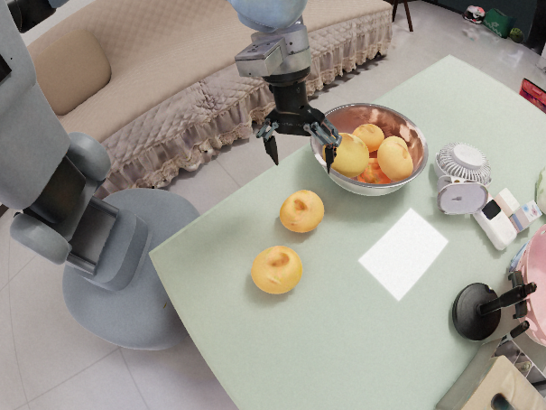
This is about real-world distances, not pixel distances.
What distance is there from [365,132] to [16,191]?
2.316 feet

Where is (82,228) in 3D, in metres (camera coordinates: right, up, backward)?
(-0.531, -0.069, -0.593)

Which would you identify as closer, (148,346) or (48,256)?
(48,256)

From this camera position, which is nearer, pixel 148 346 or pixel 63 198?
pixel 63 198

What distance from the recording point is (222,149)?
50.17 inches

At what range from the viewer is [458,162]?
480 millimetres

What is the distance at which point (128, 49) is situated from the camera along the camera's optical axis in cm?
112.6

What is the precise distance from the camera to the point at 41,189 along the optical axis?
310mm

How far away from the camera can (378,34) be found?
1.317m

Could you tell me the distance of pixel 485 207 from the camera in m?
0.439

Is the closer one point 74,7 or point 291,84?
point 291,84

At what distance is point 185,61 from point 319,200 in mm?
877

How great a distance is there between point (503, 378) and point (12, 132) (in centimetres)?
81.4

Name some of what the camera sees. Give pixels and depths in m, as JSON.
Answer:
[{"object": "black phone stand", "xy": [476, 326], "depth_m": 0.336}, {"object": "yellow fruit", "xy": [302, 214], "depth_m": 0.491}, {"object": "desk organizer box", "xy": [486, 386], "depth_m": 0.221}, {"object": "small white fan", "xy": [463, 171], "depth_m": 0.470}]

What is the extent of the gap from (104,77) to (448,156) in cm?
146.0

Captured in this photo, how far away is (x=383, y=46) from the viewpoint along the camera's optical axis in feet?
4.660

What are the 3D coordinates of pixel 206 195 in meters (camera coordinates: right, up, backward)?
(-0.295, 0.041, -1.129)

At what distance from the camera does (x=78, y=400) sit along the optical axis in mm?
656
